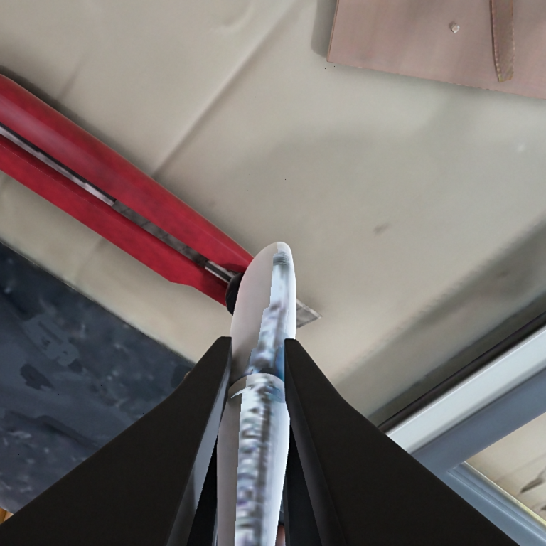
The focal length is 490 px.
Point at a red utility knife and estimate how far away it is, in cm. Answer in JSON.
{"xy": [170, 241], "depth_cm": 19.8}
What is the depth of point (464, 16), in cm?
16.2
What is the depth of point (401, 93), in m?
0.179
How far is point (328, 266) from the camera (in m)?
0.216
